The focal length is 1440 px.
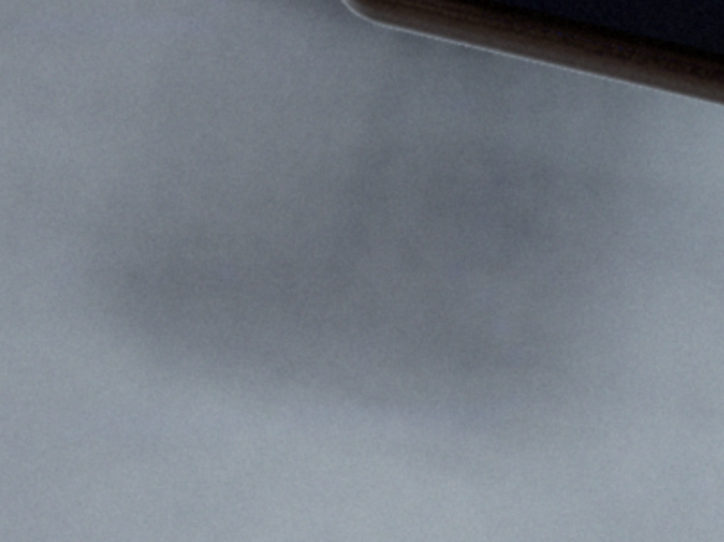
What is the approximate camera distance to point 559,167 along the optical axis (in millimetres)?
222

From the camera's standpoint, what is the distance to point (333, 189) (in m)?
0.224

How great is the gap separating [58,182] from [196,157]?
2.1 cm

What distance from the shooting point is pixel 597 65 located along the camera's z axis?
16.3 centimetres

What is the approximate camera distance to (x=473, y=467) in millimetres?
205

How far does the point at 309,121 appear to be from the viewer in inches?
8.99

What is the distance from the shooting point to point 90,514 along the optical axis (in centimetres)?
20.7

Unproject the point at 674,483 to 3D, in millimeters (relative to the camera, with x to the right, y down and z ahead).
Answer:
(45, 31, 202)

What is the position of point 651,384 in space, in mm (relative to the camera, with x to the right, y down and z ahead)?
(42, 17, 208)

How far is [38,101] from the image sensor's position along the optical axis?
233 millimetres

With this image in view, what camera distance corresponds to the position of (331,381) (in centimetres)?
21.2

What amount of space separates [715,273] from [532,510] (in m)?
0.046

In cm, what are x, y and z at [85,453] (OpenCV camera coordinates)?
(-3.9, 2.6, 21.1)

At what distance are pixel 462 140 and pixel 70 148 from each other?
60 millimetres

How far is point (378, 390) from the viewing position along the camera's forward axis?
0.211 meters
